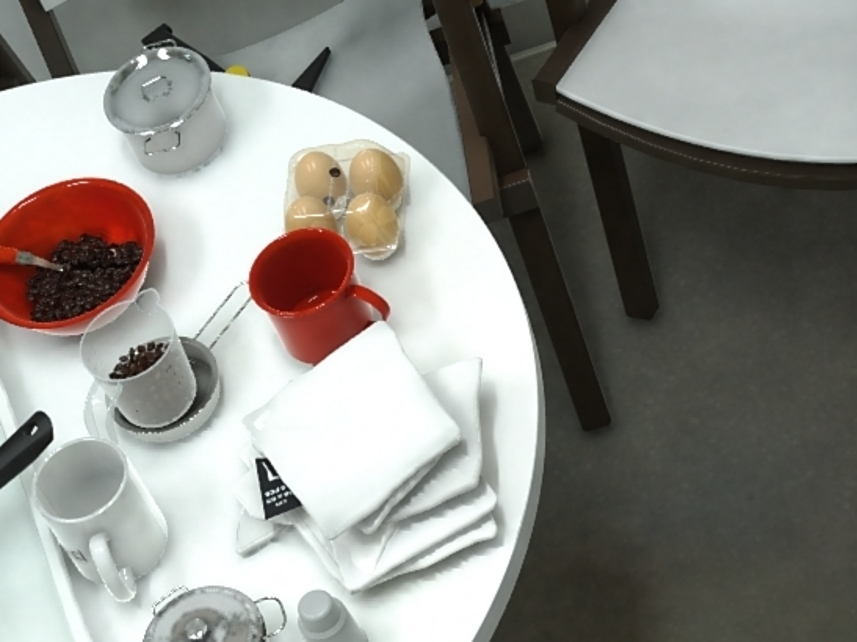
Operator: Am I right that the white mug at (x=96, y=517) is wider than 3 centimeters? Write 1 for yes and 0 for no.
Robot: 1
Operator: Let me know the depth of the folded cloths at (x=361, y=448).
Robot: 231 centimeters, roughly.
